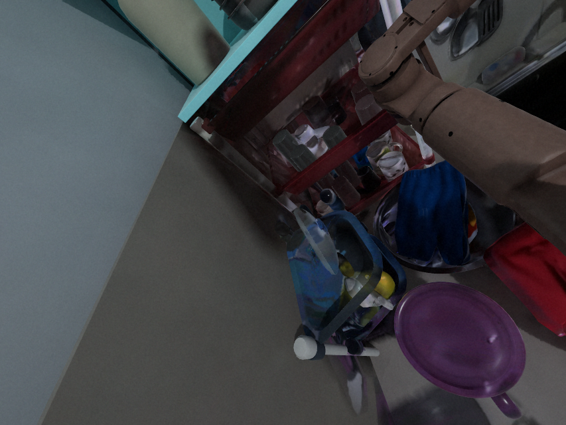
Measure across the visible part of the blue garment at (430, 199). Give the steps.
Actual size: about 23.0 cm
Opposite edges: (429, 167), (432, 254)
Size in pixels = sqrt((432 - 429)^2 + (254 - 167)^2) = 87 px
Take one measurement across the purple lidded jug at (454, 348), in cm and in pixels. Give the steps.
Actual size: about 15.9 cm
Opposite edges: (436, 386), (483, 293)
Size in pixels = sqrt((483 - 436)^2 + (386 - 293)^2) = 104 px
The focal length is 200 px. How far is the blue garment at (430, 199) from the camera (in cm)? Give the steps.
Depth = focal length * actual size / size in pixels = 200 * 23.0 / 87 = 52.9 cm
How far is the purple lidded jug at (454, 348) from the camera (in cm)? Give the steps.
Depth = focal length * actual size / size in pixels = 200 * 15.9 / 104 = 30.6 cm
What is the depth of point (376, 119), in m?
0.476
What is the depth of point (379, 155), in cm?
66.9
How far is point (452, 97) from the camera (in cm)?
23.0
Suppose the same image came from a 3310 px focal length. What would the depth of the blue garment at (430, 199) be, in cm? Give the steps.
Depth = focal length * actual size / size in pixels = 3310 * 23.0 / 87 = 875.1 cm
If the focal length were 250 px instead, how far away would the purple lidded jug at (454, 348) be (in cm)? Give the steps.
Depth = focal length * actual size / size in pixels = 250 * 15.9 / 104 = 38.2 cm
